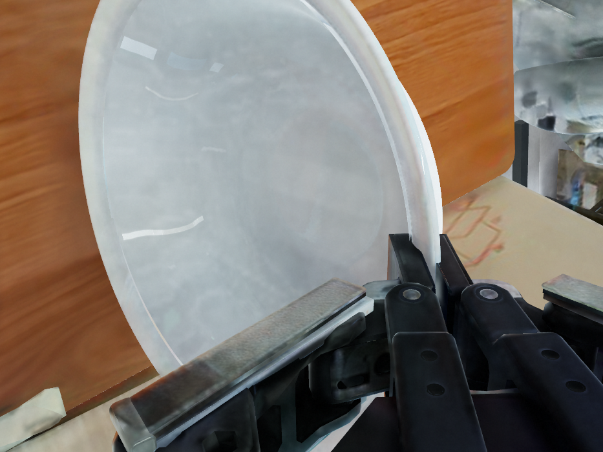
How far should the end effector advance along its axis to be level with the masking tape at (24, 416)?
0.139m
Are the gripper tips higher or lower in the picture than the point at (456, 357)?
higher
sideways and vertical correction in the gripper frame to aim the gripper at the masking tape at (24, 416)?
left: 0.223m, then down: 0.175m
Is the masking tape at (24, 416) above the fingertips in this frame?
no
